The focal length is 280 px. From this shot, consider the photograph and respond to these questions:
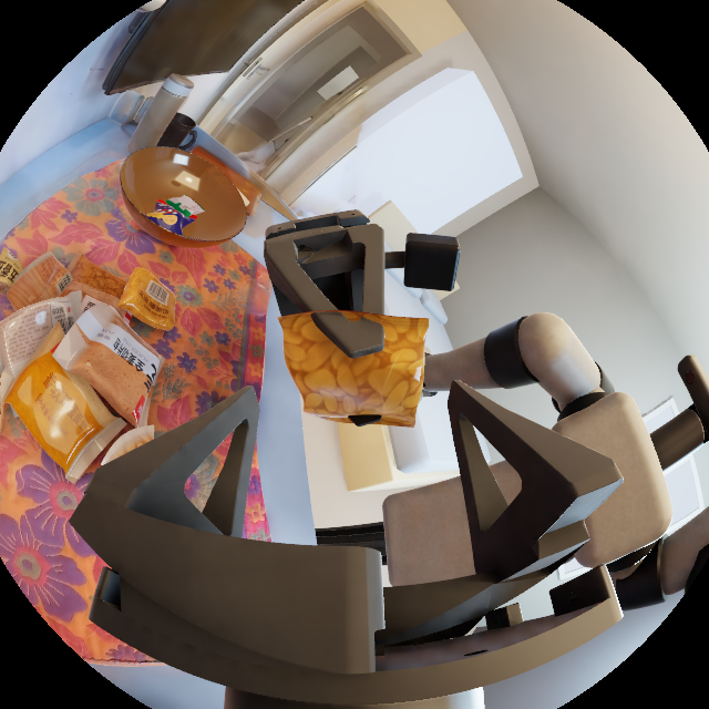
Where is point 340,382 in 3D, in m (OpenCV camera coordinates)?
(-0.006, 0.012, 0.123)

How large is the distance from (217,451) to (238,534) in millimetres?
288

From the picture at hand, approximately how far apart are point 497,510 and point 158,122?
2.552 ft

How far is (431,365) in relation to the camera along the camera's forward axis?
0.463 metres

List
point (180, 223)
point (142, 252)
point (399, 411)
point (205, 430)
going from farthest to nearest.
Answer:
1. point (180, 223)
2. point (142, 252)
3. point (399, 411)
4. point (205, 430)

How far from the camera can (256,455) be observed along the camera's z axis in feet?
1.233

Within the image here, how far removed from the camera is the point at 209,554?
35mm

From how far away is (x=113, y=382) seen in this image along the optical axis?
21.7 centimetres

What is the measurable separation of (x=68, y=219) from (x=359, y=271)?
47.8 centimetres

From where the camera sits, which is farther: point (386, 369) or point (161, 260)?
point (161, 260)

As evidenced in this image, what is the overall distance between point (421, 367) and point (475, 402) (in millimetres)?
33

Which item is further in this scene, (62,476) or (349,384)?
(62,476)

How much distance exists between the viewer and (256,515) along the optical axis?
32.4cm

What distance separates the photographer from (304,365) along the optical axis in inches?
4.90

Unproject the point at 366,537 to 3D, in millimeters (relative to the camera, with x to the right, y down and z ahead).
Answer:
(26, 406, 532)

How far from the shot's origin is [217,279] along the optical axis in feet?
1.542

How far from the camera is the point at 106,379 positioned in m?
0.210
